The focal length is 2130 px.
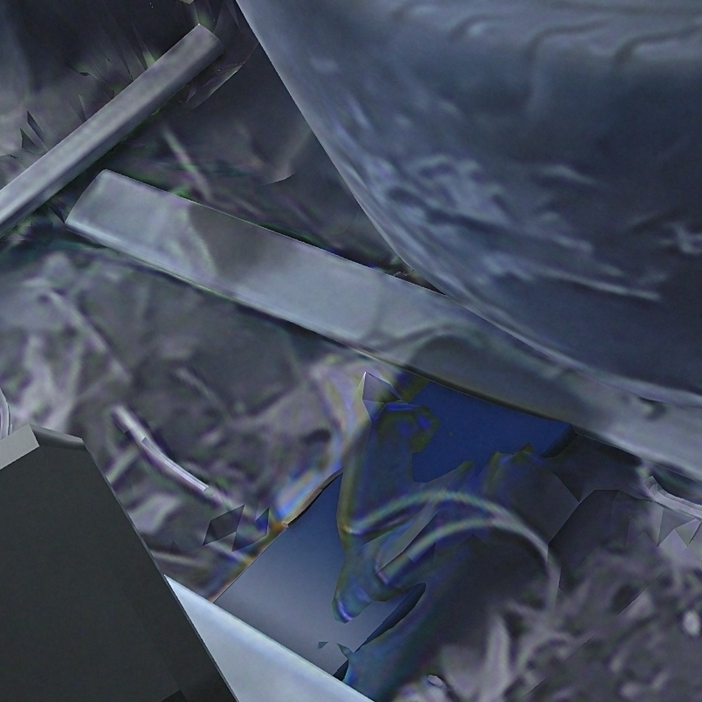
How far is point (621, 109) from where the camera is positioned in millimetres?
592

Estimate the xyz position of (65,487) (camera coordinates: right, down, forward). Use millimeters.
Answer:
(-41, 20, 307)

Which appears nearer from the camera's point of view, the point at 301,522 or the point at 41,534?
the point at 41,534

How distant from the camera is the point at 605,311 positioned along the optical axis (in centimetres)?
67.9

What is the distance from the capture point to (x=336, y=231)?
85.9 centimetres

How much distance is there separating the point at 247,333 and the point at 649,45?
1.008 feet

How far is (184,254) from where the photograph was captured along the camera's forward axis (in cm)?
87.5

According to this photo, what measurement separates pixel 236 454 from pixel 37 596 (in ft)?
1.705

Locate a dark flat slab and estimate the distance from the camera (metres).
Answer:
(304, 580), 0.751 metres

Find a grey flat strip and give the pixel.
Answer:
(305, 278)

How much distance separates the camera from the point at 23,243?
930 mm

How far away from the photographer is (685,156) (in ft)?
1.948

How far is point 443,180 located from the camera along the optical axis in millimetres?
670

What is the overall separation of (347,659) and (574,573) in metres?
0.083

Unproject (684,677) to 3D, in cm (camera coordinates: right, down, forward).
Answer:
(10.7, 10.5, 68.6)

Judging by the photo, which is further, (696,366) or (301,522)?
(301,522)

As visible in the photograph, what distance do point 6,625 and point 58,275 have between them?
621 mm

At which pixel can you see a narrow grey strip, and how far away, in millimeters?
[30,182], 938 millimeters

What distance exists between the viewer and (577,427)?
0.751 metres

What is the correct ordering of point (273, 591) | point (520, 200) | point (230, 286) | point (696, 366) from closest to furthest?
point (520, 200) < point (696, 366) < point (273, 591) < point (230, 286)
